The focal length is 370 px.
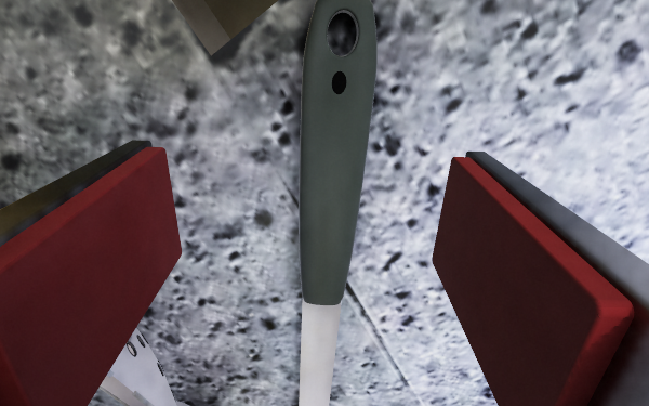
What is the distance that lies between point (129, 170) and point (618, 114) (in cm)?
17.3

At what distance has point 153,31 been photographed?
0.136 m

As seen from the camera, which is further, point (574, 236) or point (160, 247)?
point (160, 247)

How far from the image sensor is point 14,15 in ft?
0.442

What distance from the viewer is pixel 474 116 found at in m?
0.147

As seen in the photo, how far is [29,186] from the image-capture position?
0.527 ft

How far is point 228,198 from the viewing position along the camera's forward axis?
162 mm

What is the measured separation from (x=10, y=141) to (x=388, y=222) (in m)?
0.163

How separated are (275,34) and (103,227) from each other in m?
0.110

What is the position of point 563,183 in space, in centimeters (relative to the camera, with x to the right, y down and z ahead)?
(10.1, -0.8, 15.8)

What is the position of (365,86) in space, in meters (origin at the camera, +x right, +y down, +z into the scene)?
(0.014, -0.041, 0.131)

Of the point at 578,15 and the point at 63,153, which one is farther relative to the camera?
the point at 63,153

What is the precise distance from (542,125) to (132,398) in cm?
22.5

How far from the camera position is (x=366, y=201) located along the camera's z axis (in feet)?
0.531

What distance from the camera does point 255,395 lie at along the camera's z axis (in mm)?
210

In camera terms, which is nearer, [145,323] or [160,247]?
[160,247]

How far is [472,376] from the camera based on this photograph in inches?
7.96
